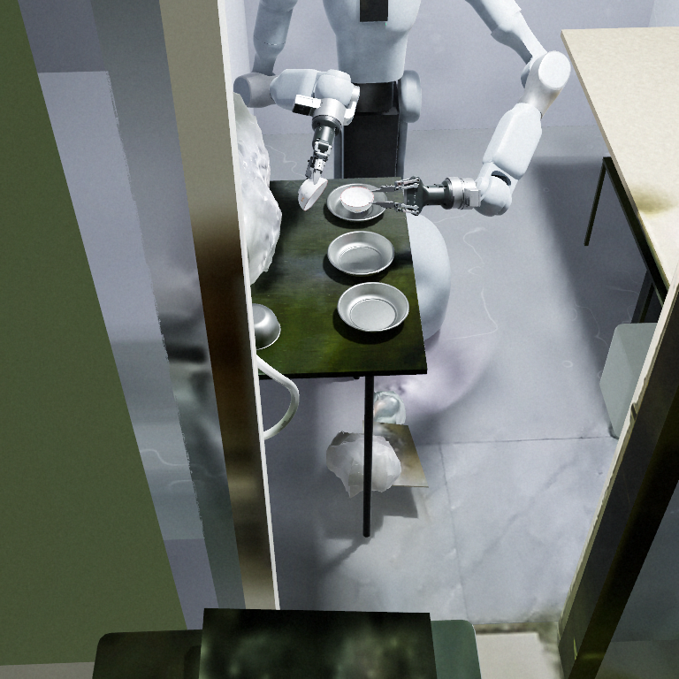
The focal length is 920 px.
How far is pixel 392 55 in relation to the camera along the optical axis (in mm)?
2378

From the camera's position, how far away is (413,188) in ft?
7.144

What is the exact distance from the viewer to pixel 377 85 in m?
2.454

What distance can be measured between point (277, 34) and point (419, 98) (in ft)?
1.374

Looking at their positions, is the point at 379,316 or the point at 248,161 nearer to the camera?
the point at 248,161

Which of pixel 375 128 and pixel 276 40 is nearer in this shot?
pixel 276 40

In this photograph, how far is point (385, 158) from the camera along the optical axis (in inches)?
104.55

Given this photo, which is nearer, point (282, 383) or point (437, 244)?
point (282, 383)

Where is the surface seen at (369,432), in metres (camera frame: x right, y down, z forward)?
(0.073, 0.230, 2.276)

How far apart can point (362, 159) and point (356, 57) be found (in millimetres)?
350

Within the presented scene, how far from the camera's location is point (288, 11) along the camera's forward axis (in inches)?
91.99

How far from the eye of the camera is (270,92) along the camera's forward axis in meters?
2.421

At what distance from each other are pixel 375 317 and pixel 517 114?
61.2cm

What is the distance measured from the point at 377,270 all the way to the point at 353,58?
0.584 meters

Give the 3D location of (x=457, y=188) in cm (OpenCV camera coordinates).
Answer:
(27.9, -35.6, 218.1)

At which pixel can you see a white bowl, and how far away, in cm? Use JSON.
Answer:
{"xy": [362, 195], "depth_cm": 244.9}

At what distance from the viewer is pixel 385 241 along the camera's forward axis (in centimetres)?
230.5

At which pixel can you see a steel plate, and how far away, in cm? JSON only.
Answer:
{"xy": [375, 309], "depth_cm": 216.8}

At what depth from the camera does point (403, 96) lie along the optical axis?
2.493 m

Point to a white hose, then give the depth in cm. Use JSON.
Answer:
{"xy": [283, 382], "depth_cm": 179.8}
